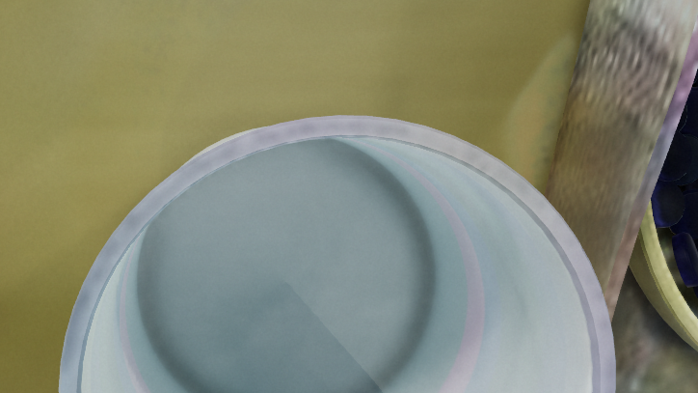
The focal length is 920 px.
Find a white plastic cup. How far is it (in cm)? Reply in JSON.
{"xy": [439, 300], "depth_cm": 31.3}
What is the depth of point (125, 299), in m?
0.276
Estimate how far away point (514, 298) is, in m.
0.237
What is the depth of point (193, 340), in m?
0.323
